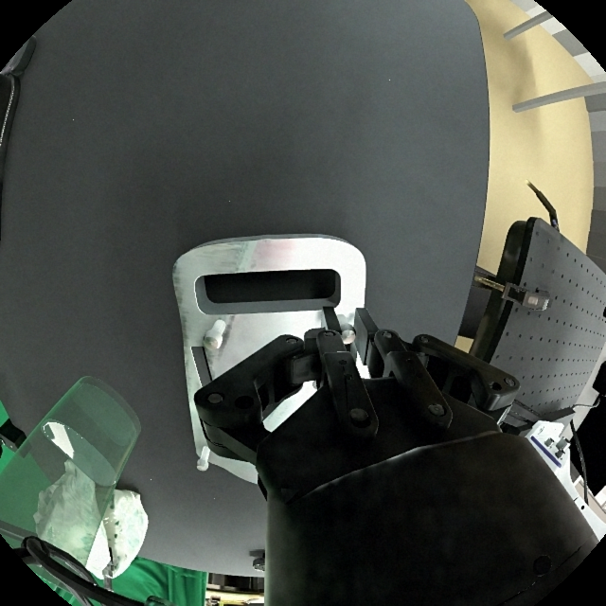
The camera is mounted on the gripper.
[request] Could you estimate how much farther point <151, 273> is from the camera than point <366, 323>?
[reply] 1.9 inches
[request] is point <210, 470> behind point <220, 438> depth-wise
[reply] yes
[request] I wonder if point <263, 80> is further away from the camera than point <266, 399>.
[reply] yes
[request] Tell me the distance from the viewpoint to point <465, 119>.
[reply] 6.7 inches
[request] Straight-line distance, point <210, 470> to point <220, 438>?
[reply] 10.5 inches
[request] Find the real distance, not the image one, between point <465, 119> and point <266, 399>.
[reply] 10.9 inches
